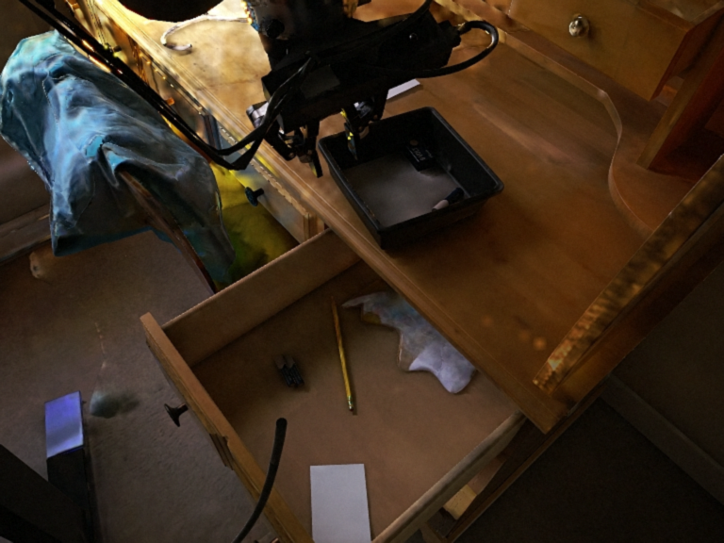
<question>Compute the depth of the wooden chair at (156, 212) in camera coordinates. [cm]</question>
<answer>around 67.5 cm</answer>
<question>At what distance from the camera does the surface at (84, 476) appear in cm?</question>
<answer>around 113.8 cm</answer>
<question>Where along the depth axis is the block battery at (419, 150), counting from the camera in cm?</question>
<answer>around 72.8 cm</answer>
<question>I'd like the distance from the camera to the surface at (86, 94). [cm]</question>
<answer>around 70.8 cm</answer>
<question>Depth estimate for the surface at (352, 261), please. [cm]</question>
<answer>around 82.1 cm</answer>
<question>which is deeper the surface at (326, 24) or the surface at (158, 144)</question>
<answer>the surface at (158, 144)</answer>
